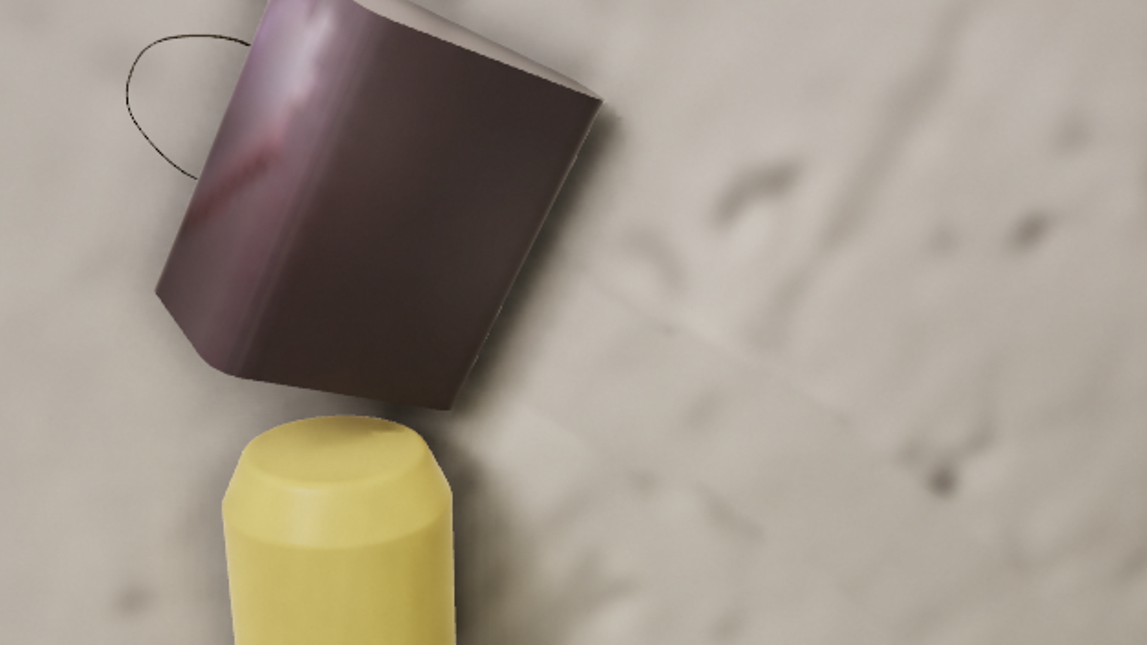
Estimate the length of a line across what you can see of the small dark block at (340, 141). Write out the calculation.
Real size ≈ 2.0 cm
Edges: (228, 375), (408, 0)
Size in pixels = √((408 − 228)² + (375 − 0)²) = 416 px
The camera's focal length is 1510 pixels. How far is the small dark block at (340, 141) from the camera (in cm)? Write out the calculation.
Depth = focal length × real size ÷ size in pixels = 1510 × 2.0 ÷ 416 = 7.3 cm
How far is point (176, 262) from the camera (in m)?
0.080
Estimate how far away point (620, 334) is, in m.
0.088
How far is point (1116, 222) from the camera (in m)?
0.086
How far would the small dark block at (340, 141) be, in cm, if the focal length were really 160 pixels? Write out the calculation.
Depth = focal length × real size ÷ size in pixels = 160 × 2.0 ÷ 416 = 0.8 cm
